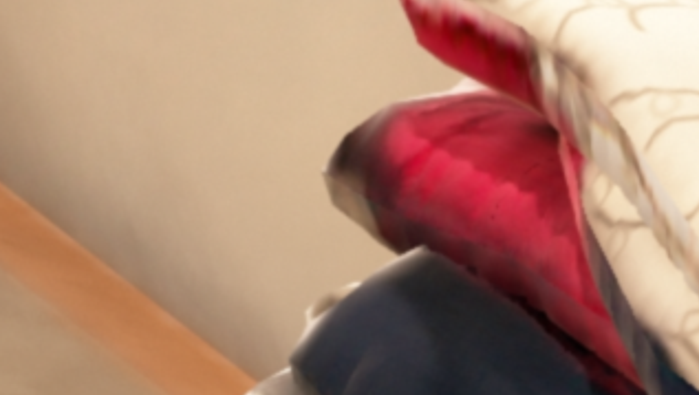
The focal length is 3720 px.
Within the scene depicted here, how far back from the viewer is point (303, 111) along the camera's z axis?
0.932 m

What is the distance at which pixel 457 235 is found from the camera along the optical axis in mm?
661

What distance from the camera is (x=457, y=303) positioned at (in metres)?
0.652

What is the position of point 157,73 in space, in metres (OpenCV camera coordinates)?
(-0.051, -0.033, 0.993)

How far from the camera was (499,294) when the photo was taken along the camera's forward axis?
0.652 meters

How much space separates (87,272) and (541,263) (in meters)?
0.383

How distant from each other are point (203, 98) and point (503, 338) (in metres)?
0.345

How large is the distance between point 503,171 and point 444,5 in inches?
1.23

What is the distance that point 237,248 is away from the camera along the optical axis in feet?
3.143

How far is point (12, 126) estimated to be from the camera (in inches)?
41.78

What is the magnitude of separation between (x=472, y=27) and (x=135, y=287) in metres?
0.363

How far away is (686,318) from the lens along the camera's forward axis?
1.821ft

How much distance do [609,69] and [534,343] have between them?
5.7 cm

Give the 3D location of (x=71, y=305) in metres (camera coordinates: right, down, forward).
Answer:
(-0.073, 0.028, 0.978)

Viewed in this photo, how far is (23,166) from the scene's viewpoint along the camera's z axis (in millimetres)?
1055

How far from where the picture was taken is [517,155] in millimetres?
662

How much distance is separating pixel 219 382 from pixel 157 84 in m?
0.094

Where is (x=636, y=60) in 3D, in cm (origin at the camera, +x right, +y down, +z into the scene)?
(4.6, -2.2, 60.1)
